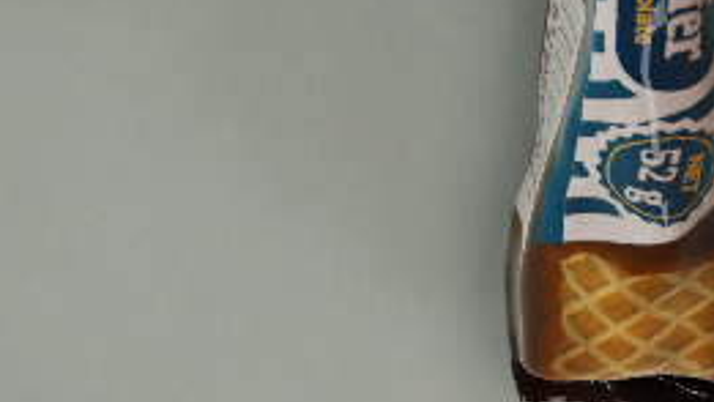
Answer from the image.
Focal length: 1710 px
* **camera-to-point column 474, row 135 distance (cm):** 21.3
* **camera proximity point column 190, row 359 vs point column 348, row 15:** point column 348, row 15
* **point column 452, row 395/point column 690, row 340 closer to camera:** point column 690, row 340
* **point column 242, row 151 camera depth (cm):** 21.5
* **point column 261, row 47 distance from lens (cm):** 20.6
